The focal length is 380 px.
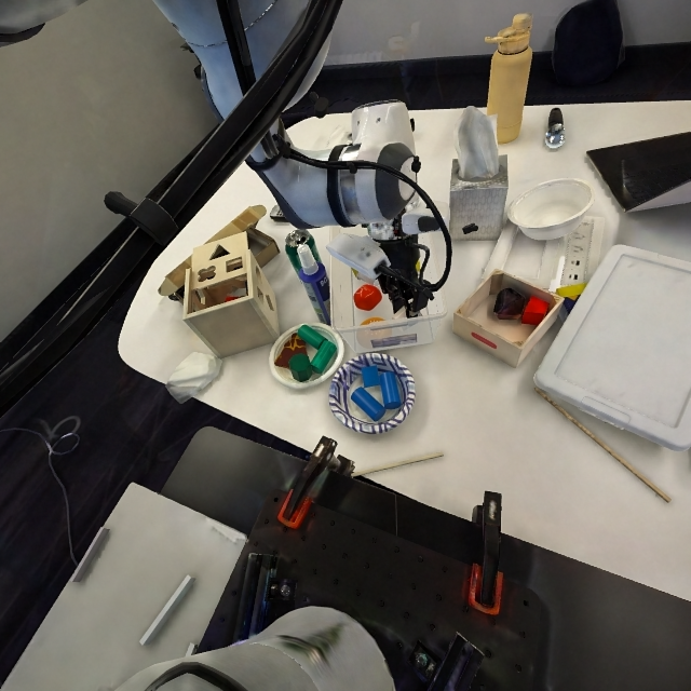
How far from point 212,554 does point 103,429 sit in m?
1.586

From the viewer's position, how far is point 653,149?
33.83 inches

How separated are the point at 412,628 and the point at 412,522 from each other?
0.097 meters

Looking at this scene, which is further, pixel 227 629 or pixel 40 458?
pixel 40 458

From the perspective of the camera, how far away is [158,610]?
415 millimetres

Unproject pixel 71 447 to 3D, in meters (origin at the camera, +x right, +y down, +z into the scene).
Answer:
(-1.227, 0.458, 1.683)

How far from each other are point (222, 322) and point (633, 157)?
0.984m

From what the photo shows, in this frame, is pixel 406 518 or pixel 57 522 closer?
pixel 406 518

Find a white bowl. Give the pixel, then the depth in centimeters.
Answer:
[530,211], 81.4 centimeters

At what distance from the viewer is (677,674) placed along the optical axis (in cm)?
31.8

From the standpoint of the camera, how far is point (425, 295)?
0.453m

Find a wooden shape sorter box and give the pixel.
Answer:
[227, 329]

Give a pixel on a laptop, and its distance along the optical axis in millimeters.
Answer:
(652, 162), 837 millimeters

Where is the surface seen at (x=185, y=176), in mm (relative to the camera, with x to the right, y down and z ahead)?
(-44, -46, 103)

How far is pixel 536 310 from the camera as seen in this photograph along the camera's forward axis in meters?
0.660

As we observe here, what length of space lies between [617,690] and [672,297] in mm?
551

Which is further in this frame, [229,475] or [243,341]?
[243,341]

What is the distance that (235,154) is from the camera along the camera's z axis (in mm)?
113

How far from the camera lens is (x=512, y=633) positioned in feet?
1.126

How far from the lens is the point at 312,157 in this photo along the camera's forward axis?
474 mm
